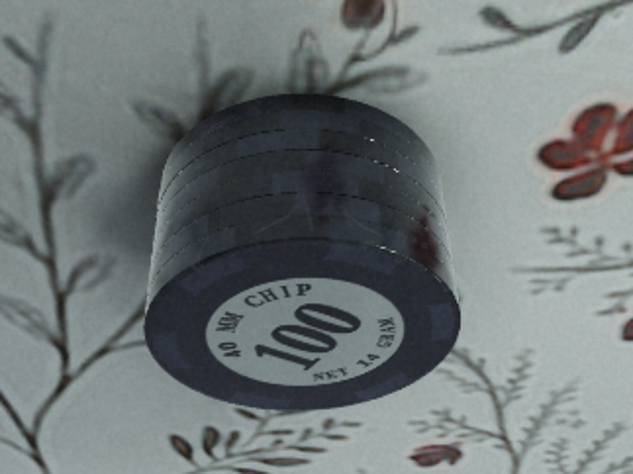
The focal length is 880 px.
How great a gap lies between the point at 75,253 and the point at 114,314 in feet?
0.054

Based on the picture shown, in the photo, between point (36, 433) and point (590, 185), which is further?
point (36, 433)

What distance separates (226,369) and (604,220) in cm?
6.3

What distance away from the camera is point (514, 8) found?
10.4 cm

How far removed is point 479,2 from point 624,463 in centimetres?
14.4

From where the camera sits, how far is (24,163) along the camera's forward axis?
0.124m

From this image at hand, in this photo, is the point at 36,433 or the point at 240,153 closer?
the point at 240,153

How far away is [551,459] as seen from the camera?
20.3 centimetres

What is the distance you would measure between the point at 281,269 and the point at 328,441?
0.321ft

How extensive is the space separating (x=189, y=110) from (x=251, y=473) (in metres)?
0.109

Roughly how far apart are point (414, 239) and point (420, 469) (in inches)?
4.50

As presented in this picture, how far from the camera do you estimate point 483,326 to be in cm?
15.8

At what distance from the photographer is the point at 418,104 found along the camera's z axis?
0.116 m

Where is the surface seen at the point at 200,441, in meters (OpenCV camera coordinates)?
(-0.024, 0.043, 0.188)

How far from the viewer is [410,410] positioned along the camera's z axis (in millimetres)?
182

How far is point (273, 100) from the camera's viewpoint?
0.113 meters

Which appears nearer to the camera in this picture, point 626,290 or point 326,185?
point 326,185

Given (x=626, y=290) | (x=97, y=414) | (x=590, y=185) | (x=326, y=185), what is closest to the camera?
(x=326, y=185)

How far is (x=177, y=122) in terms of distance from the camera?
0.388 feet

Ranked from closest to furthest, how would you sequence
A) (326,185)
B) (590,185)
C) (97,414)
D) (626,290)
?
1. (326,185)
2. (590,185)
3. (626,290)
4. (97,414)

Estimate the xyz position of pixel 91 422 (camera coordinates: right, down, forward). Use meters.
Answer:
(-0.044, 0.036, 0.180)

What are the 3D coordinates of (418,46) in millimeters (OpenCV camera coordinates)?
(13, -24, 109)

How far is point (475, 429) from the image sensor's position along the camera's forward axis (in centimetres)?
19.0
